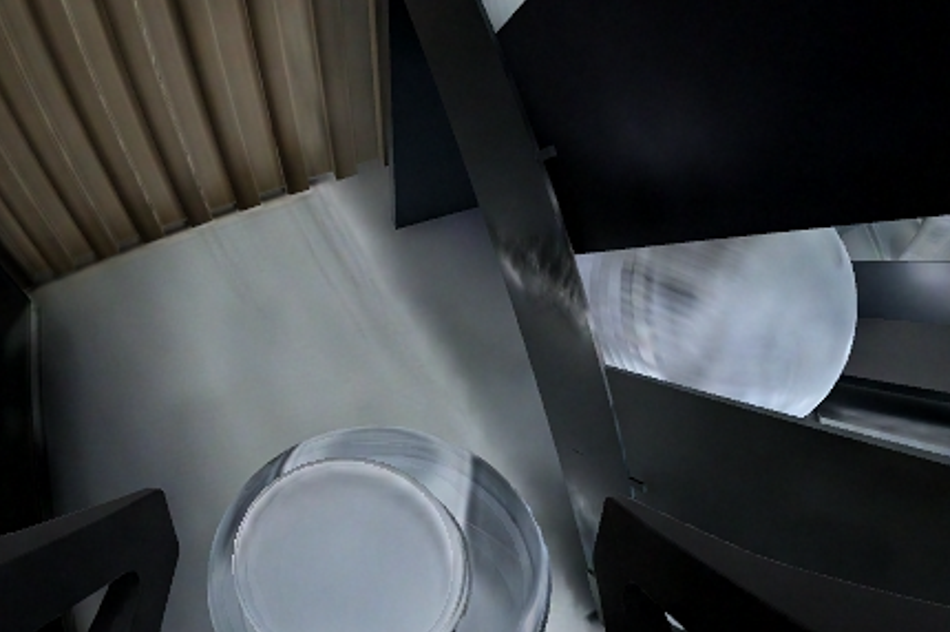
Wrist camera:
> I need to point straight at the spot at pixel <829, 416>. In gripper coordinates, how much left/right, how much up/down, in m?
The gripper should go 0.184 metres right and 0.044 metres down.
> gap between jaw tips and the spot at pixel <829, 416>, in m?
Close to 0.212 metres.
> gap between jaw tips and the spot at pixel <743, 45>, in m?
Close to 0.101 metres.
